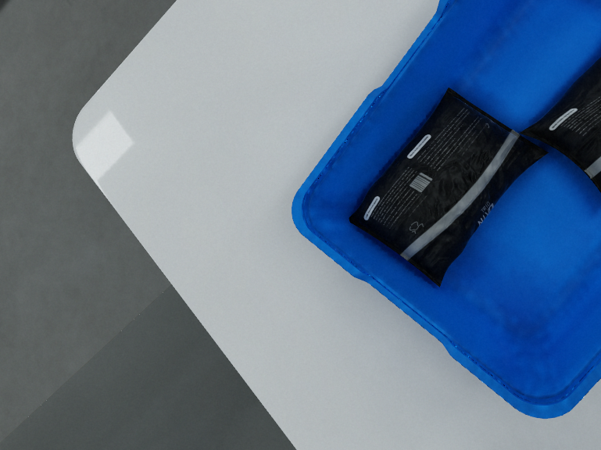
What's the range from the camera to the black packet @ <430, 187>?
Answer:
16.4 inches.
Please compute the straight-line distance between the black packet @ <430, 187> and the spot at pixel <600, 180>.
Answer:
4.7 inches.
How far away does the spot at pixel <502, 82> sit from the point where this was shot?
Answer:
17.8 inches.
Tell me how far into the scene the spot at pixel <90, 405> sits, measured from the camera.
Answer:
55.9 inches.
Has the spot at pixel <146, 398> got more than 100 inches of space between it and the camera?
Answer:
No.
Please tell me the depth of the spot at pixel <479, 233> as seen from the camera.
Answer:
17.7 inches.
